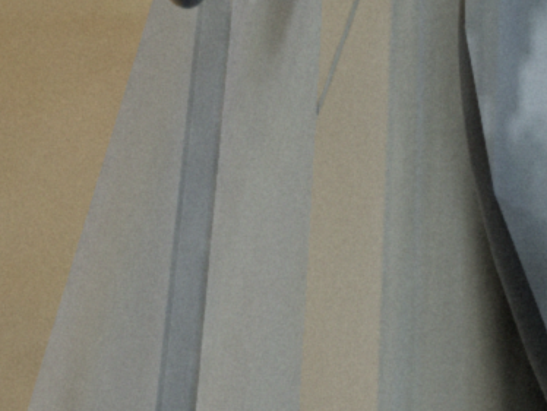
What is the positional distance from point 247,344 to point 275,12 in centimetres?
8.6

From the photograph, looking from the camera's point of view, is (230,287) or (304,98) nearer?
(304,98)

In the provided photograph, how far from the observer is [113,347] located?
0.791m

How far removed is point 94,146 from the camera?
1758mm

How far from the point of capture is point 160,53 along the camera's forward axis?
83.5cm

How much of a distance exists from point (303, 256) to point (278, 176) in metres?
0.051

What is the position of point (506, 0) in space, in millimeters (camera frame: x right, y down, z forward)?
(26, -23, 391)

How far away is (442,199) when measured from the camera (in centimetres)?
41.1

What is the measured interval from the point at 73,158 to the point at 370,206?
4.343ft

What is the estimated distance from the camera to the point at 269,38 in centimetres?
65.7

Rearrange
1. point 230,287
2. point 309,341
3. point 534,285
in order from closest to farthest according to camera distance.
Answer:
point 534,285 < point 309,341 < point 230,287

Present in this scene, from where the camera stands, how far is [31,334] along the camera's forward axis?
1655mm

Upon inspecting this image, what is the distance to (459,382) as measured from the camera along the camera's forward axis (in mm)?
388

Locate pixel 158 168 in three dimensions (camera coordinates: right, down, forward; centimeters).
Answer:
(-2.6, -0.8, 77.8)

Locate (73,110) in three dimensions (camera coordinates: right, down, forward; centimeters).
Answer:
(-10.2, -4.9, 177.3)

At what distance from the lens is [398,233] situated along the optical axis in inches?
16.20

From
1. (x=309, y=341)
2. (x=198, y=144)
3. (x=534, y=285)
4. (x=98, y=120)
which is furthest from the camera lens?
(x=98, y=120)

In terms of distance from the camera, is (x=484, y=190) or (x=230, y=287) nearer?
(x=484, y=190)

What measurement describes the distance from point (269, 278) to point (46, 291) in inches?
43.15

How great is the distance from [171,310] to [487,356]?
0.313 meters

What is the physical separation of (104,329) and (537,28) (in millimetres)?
446

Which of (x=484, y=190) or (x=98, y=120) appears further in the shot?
(x=98, y=120)

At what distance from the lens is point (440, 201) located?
0.411m
